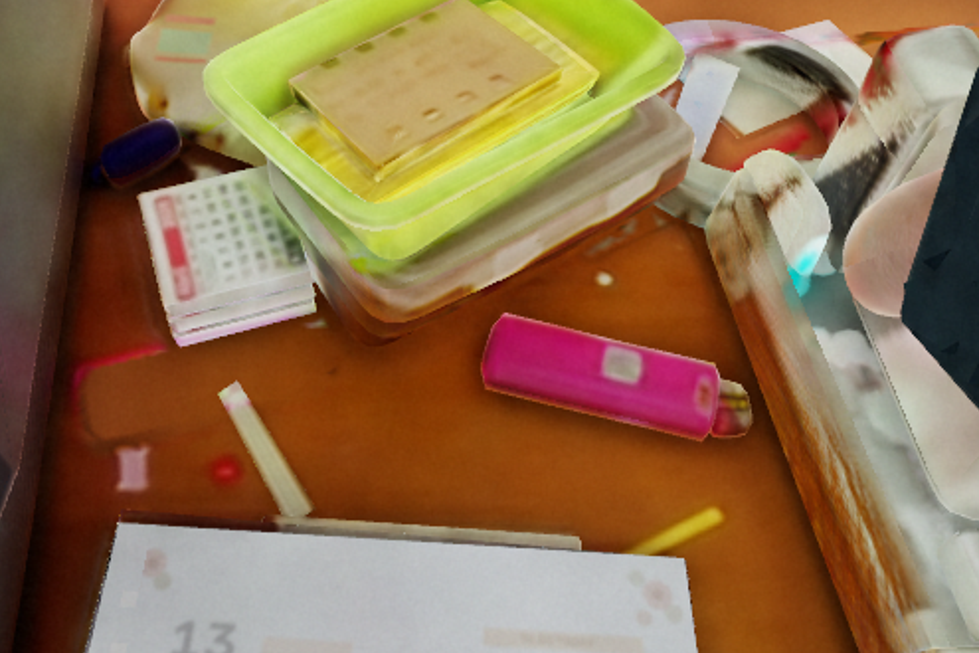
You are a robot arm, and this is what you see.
the bright pink lighter at [578, 382] width (real) = 2.4 cm
the tan rectangular slab at [481, 78] depth value = 28.9 cm
distance between the bright pink lighter at [578, 382] and the lime green plastic basket at [592, 24] = 11.1 cm
the bright pink lighter at [578, 382] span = 8.1 cm
range to the lime green plastic basket at [592, 24] = 30.0 cm
